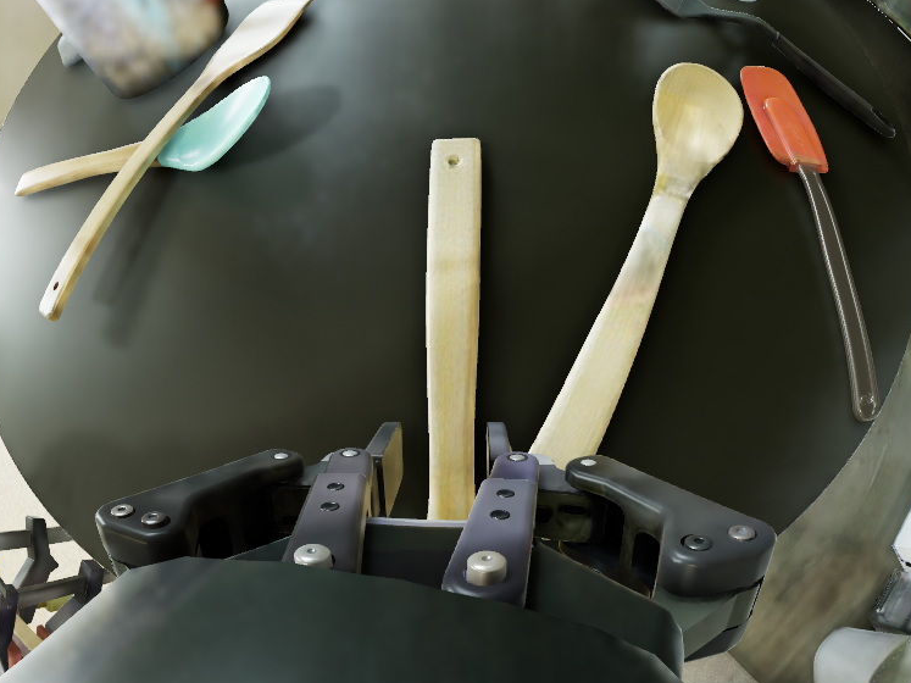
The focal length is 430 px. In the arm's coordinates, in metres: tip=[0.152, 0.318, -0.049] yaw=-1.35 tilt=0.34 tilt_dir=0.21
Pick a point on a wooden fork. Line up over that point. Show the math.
Wooden fork: pixel (448, 450)
Spot straight below the gripper: (445, 447)
Gap right in the image ≈ 0.001 m
Gap up in the image ≈ -0.002 m
Image right, in the arm's axes = (cos(yaw), sin(yaw)) = (cos(-1.35), sin(-1.35)) = (0.219, -0.976)
Image up, in the arm's axes = (-sin(yaw), cos(yaw)) = (0.976, 0.219)
Move = gap right × image right + gap up × image up = 0.001 × (0.219, -0.976) + (-0.002) × (0.976, 0.219) = (-0.002, -0.001) m
Goal = tip + move = (0.152, 0.318) + (-0.002, -0.001) = (0.150, 0.317) m
Distance to move = √((-0.002)² + (-0.001)²) = 0.002 m
Already lined up (within 0.02 m)? 0.002 < 0.02, so yes
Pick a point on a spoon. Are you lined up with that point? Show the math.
Spoon: pixel (235, 118)
Spot straight below the gripper: (445, 447)
Gap right in the image ≈ -0.127 m
Gap up in the image ≈ 0.172 m
Image right, in the arm's axes = (cos(yaw), sin(yaw)) = (cos(-1.35), sin(-1.35)) = (0.219, -0.976)
Image up, in the arm's axes = (-sin(yaw), cos(yaw)) = (0.976, 0.219)
Move = gap right × image right + gap up × image up = -0.127 × (0.219, -0.976) + 0.172 × (0.976, 0.219) = (0.140, 0.162) m
Goal = tip + move = (0.152, 0.318) + (0.140, 0.162) = (0.292, 0.480) m
Distance to move = √(0.140² + 0.162²) = 0.214 m
Lined up (within 0.02 m)? 0.214 ≥ 0.02, so no
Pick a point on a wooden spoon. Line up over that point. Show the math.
Wooden spoon: pixel (575, 420)
Spot straight below the gripper: (445, 447)
Gap right in the image ≈ 0.052 m
Gap up in the image ≈ 0.010 m
Image right, in the arm's axes = (cos(yaw), sin(yaw)) = (cos(-1.35), sin(-1.35)) = (0.219, -0.976)
Image up, in the arm's axes = (-sin(yaw), cos(yaw)) = (0.976, 0.219)
Move = gap right × image right + gap up × image up = 0.052 × (0.219, -0.976) + 0.010 × (0.976, 0.219) = (0.021, -0.049) m
Goal = tip + move = (0.152, 0.318) + (0.021, -0.049) = (0.173, 0.269) m
Distance to move = √(0.021² + (-0.049)²) = 0.053 m
Already lined up (within 0.02 m)? 0.053 ≥ 0.02, so no
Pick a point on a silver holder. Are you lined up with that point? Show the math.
Silver holder: pixel (116, 1)
Spot straight below the gripper: (445, 447)
Gap right in the image ≈ -0.228 m
Gap up in the image ≈ 0.251 m
Image right, in the arm's axes = (cos(yaw), sin(yaw)) = (cos(-1.35), sin(-1.35)) = (0.219, -0.976)
Image up, in the arm's axes = (-sin(yaw), cos(yaw)) = (0.976, 0.219)
Move = gap right × image right + gap up × image up = -0.228 × (0.219, -0.976) + 0.251 × (0.976, 0.219) = (0.195, 0.277) m
Goal = tip + move = (0.152, 0.318) + (0.195, 0.277) = (0.347, 0.595) m
Distance to move = √(0.195² + 0.277²) = 0.339 m
Lined up (within 0.02 m)? 0.339 ≥ 0.02, so no
